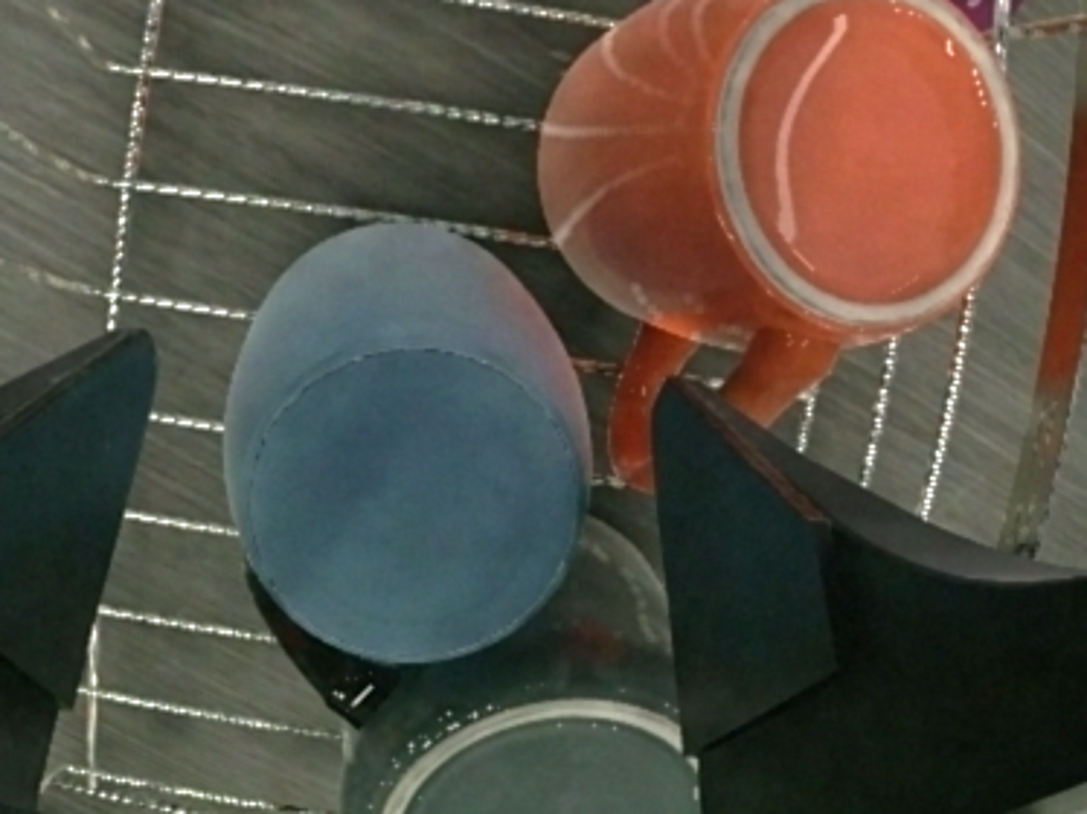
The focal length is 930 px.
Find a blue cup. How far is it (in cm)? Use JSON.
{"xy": [402, 414], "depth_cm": 13.3}
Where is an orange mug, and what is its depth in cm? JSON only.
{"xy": [853, 143], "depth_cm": 13.5}
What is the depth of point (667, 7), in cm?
16.3
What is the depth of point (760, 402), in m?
0.157
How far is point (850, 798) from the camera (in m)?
0.075
